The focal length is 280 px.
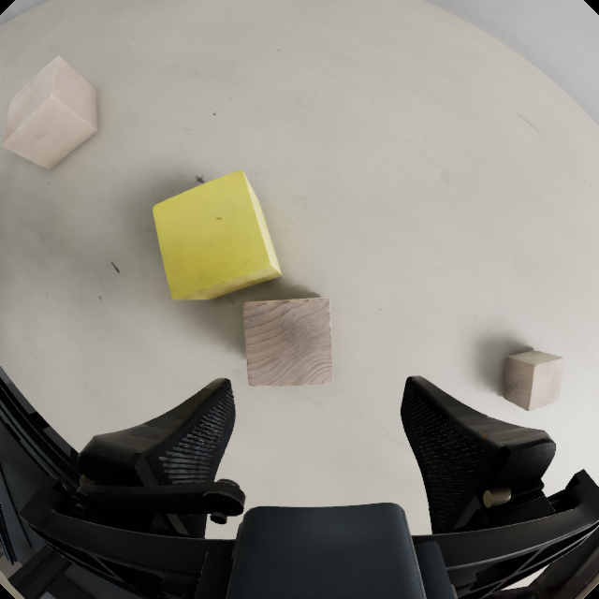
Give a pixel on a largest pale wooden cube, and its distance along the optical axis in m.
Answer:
(45, 134), 0.169 m

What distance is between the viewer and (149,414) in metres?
0.21

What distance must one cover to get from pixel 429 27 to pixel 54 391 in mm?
594

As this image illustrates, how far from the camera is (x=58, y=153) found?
0.20 m

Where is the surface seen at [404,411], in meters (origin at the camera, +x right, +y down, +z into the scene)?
(0.046, 0.049, 0.112)

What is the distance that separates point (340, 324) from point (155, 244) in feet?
0.53

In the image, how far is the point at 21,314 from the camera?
8.64 inches

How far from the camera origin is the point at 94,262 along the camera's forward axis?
0.21m

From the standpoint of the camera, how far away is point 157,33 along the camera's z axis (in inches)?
8.38

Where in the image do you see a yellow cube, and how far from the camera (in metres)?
(228, 228), 0.148 metres

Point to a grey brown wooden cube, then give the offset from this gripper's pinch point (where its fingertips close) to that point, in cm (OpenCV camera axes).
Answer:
(283, 328), offset (-1.7, -2.5, 3.9)

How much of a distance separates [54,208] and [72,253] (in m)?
0.07

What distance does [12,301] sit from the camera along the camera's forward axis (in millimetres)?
220

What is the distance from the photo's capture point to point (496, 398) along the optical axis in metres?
0.20

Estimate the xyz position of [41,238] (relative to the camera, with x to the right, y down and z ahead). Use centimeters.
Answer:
(-28.5, -6.8, 21.8)

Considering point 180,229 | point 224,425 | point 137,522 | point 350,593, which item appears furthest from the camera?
point 180,229

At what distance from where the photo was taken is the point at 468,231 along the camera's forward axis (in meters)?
0.20

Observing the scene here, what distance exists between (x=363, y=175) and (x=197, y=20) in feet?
0.98

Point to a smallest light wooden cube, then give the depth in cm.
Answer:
[533, 371], 16.2 cm

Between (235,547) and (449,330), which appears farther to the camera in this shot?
(449,330)
